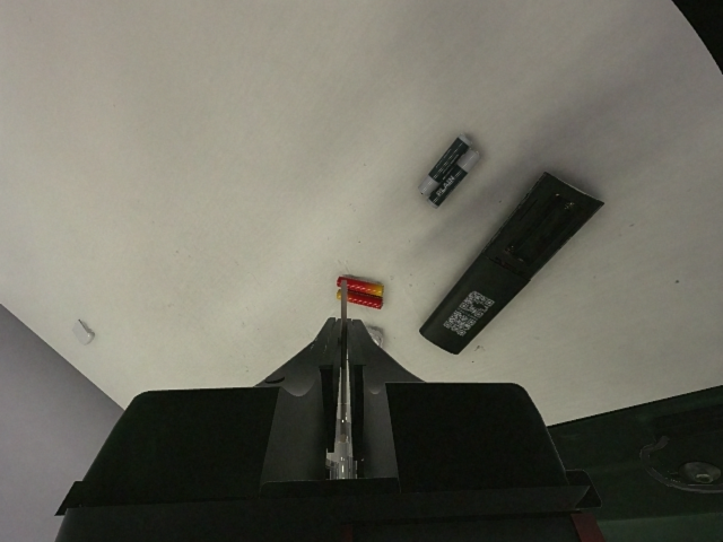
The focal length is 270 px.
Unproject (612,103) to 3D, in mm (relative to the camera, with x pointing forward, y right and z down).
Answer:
(151, 140, -94)

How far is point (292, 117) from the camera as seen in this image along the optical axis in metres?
0.21

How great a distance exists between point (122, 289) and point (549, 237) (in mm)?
500

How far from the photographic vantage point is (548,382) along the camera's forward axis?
237mm

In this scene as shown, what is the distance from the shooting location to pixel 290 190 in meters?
0.23

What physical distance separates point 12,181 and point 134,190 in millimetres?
215

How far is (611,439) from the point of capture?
9.76 inches

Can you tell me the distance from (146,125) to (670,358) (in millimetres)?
472

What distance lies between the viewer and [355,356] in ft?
0.32

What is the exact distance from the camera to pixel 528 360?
0.23 metres

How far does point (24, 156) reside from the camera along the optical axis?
1.050 ft

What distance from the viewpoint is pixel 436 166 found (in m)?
0.18

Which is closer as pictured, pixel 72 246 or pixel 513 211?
pixel 513 211

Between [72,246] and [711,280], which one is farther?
[72,246]

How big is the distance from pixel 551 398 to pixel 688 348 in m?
0.10

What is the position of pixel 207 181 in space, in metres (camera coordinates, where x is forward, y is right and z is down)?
(0.256, -0.146, -0.085)

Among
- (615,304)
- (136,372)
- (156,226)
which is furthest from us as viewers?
(136,372)
